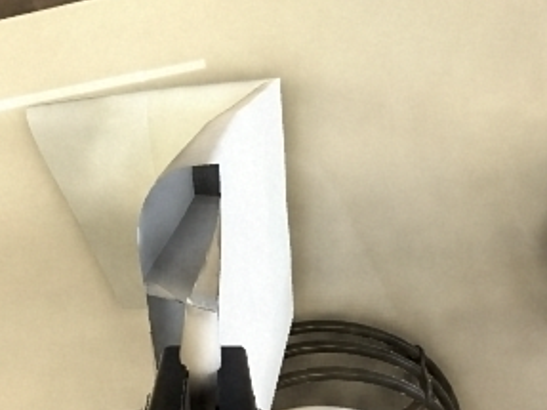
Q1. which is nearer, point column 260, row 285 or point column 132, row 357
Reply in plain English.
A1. The closer one is point column 260, row 285.

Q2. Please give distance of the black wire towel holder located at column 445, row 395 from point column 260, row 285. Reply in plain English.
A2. Close to 16 centimeters.

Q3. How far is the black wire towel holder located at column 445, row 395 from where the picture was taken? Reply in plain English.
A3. The camera is 30 centimeters from the black wire towel holder located at column 445, row 395.

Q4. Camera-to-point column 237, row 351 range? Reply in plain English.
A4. Roughly 12 centimeters from the viewpoint.

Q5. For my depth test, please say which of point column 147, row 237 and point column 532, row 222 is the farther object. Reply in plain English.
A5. Point column 532, row 222 is deeper.

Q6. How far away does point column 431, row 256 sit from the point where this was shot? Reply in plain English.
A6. Estimated at 27 centimeters.

